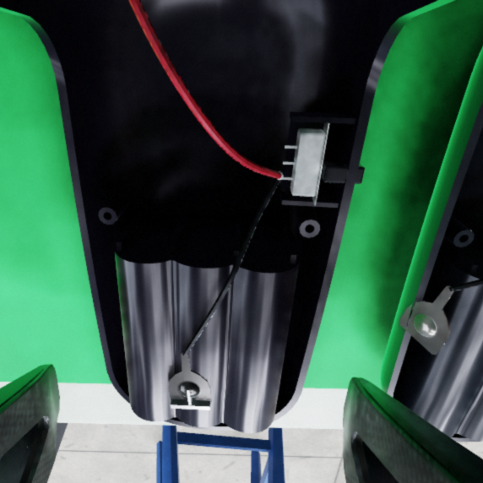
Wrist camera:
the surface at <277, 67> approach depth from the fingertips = 20 mm
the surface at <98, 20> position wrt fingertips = Left by 21 mm, up by 83 mm, forward by 15 mm
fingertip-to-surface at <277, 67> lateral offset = Right by 17 mm
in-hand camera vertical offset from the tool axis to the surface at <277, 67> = Up by 74 mm
